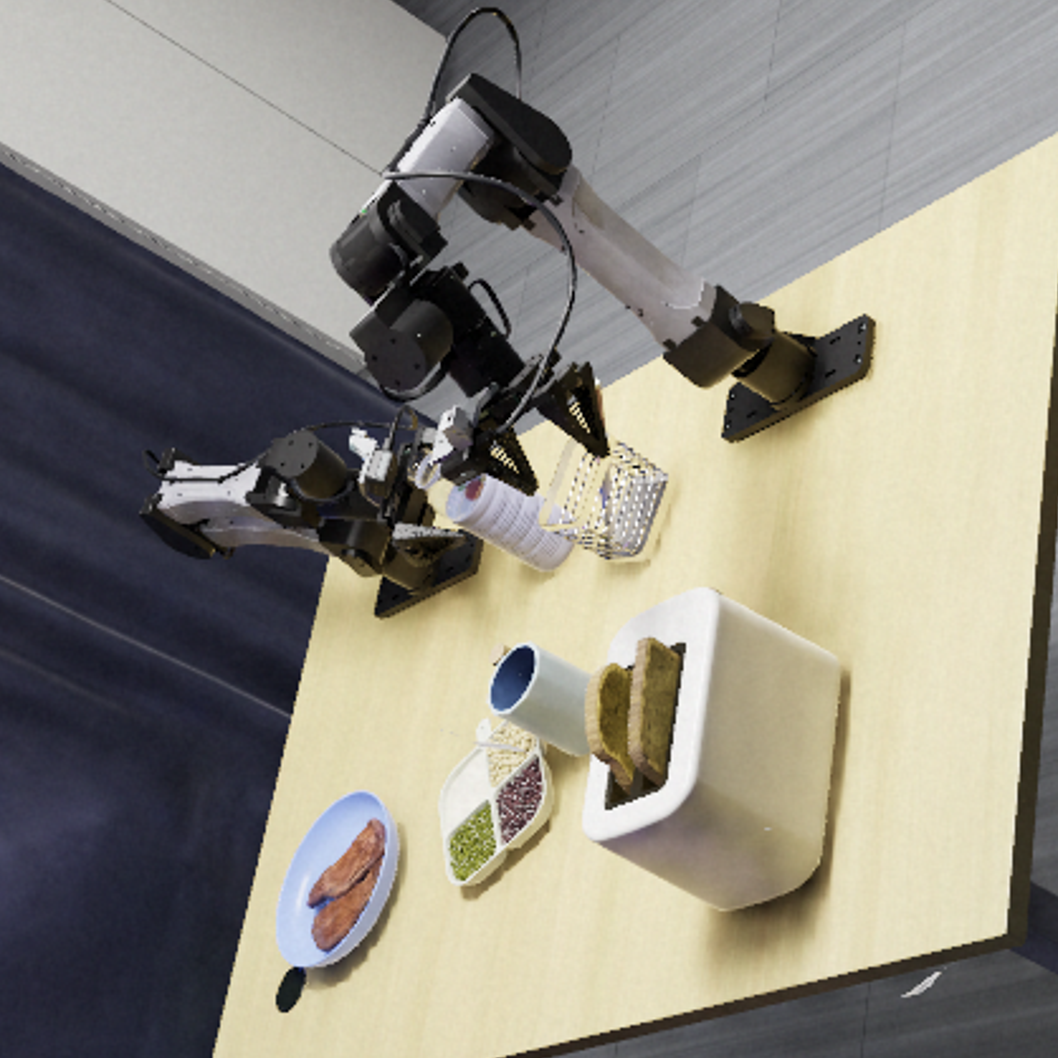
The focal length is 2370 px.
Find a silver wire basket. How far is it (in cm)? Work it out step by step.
Position in the image: (631, 527)
Edge pixels: (583, 548), (632, 450)
Size in pixels = √((632 - 583)² + (548 - 450)²) = 110 px
Real size ≈ 11.4 cm
Depth = focal length · real size / size in pixels = 2370 · 11.4 / 110 = 245.6 cm
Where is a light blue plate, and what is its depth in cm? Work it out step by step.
Position in the image: (330, 844)
Edge pixels: (295, 966), (379, 798)
Size in pixels = √((379 - 295)² + (966 - 798)²) = 188 px
Real size ≈ 21.2 cm
Depth = focal length · real size / size in pixels = 2370 · 21.2 / 188 = 267.3 cm
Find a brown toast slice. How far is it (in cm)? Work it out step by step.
Position in the image: (646, 742)
Edge pixels: (643, 774), (659, 640)
Size in pixels = √((659 - 643)² + (774 - 640)²) = 135 px
Real size ≈ 12.1 cm
Depth = focal length · real size / size in pixels = 2370 · 12.1 / 135 = 212.4 cm
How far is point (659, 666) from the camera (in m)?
2.035
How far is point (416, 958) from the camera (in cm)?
252.9
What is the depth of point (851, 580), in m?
2.181
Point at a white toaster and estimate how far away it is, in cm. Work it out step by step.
Position in the image: (758, 692)
Edge pixels: (692, 895), (739, 602)
Size in pixels = √((739 - 692)² + (895 - 602)²) = 297 px
Real size ≈ 25.9 cm
Depth = focal length · real size / size in pixels = 2370 · 25.9 / 297 = 206.7 cm
